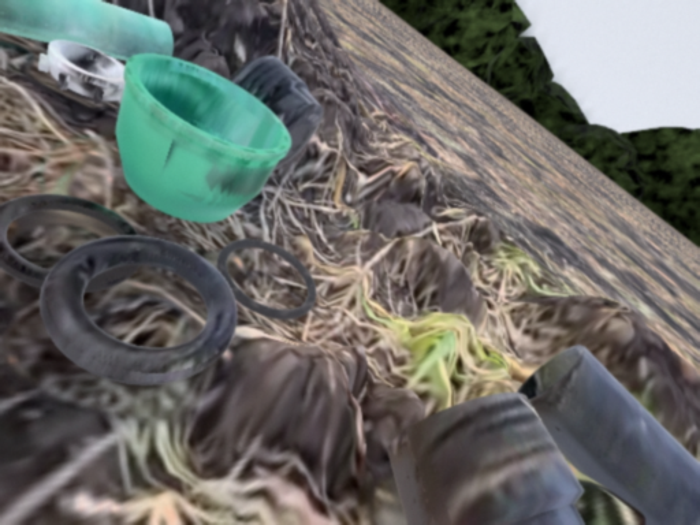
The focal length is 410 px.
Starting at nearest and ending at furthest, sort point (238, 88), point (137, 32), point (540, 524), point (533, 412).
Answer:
1. point (540, 524)
2. point (533, 412)
3. point (238, 88)
4. point (137, 32)

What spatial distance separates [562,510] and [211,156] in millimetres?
153

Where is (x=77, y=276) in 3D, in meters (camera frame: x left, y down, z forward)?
(0.075, 0.004, 0.111)

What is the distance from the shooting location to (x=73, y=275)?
110 millimetres

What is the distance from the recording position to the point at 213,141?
0.145 m

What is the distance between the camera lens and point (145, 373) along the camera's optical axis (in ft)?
0.342

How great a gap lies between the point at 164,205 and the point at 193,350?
0.259 ft

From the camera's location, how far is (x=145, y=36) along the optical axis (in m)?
0.225

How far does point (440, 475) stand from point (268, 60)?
20.4 cm

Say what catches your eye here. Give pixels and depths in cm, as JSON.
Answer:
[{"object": "green nut", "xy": [201, 148], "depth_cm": 14.7}, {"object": "dark seal ring", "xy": [156, 368], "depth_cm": 10.6}, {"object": "white grip ring", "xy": [111, 79], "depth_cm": 19.5}]

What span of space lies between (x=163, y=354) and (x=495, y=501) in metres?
0.091

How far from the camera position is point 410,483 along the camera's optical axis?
0.370 ft

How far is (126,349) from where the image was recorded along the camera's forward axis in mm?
104

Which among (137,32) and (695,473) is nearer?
(695,473)

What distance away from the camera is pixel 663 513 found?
133 mm

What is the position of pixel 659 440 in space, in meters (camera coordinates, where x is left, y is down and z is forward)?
(-0.104, 0.060, 0.137)

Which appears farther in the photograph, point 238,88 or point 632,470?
point 238,88

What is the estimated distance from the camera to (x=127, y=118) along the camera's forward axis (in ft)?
0.493
